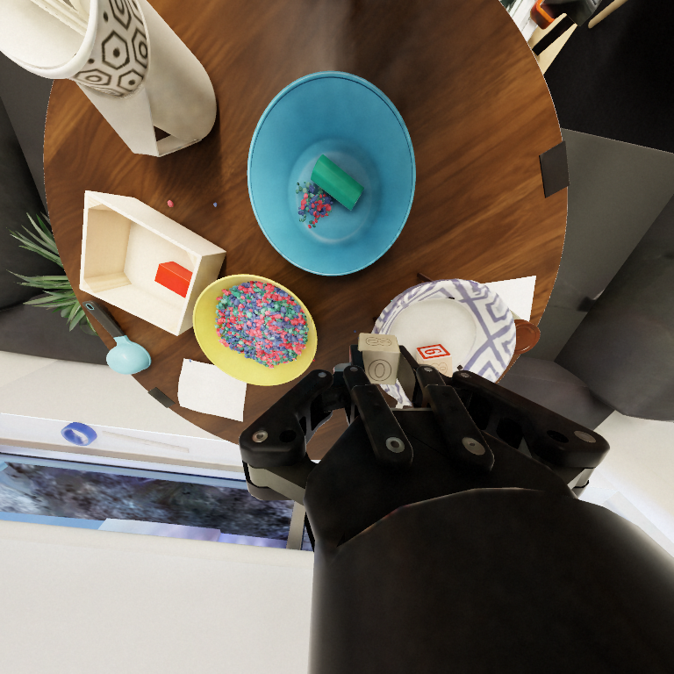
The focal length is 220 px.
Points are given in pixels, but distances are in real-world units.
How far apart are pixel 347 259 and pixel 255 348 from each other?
20.7cm

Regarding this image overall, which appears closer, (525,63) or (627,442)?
(525,63)

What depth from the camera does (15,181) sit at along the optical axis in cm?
78.6

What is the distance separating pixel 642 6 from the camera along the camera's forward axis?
861 millimetres

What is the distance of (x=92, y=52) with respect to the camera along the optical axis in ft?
0.453

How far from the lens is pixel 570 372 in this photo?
1061 millimetres

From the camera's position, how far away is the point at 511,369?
99.7 cm

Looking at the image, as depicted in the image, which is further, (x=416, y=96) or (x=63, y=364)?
(x=63, y=364)

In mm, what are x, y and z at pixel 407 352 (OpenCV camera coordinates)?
(50, 11, 154)

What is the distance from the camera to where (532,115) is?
247 millimetres

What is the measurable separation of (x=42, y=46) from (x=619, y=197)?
1.486m

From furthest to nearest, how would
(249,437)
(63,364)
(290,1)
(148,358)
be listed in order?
(63,364), (148,358), (290,1), (249,437)

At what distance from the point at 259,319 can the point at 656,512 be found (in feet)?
5.095

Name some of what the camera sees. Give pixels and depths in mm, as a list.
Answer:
- blue bowl [279, 161]: 249 mm
- white pitcher mug [171, 73]: 185 mm
- wooden block [381, 362]: 157 mm
- wooden box [111, 265]: 312 mm
- white napkin [205, 394]: 443 mm

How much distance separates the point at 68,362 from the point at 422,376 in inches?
64.41

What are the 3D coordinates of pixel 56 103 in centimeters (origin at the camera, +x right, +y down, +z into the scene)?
(-33.2, -27.6, 25.6)

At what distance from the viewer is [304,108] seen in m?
0.216

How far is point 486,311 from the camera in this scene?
0.733 ft
